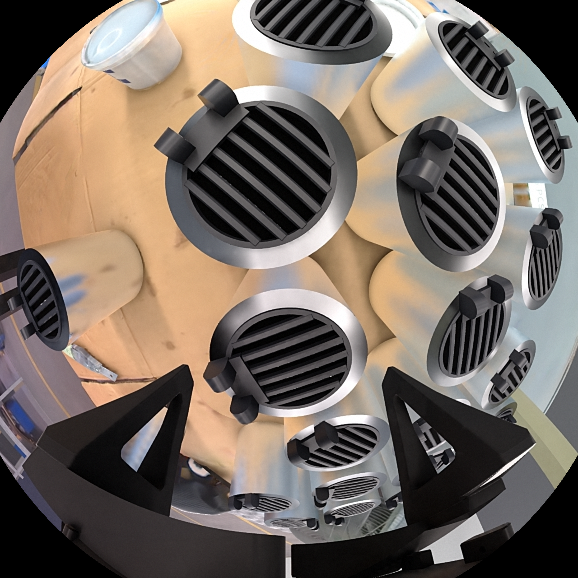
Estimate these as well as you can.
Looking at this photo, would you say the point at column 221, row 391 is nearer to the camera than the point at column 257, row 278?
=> Yes.
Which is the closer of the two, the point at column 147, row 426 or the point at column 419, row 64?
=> The point at column 419, row 64.
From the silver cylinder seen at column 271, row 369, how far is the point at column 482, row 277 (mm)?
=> 134 millimetres.
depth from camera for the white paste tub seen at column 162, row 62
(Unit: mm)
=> 115 millimetres.
